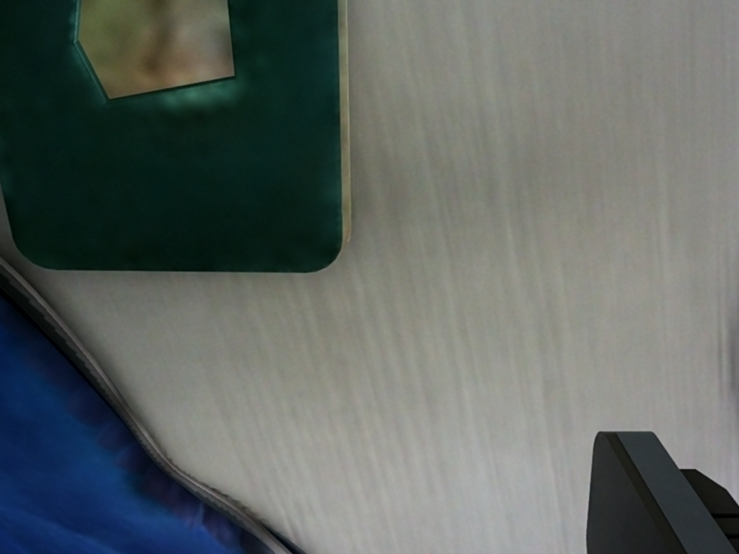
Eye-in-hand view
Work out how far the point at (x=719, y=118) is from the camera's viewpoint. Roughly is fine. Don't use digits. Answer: Nineteen centimetres
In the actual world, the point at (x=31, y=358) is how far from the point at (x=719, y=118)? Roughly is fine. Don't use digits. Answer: Eighteen centimetres
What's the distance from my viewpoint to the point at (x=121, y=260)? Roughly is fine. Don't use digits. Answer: Eighteen centimetres
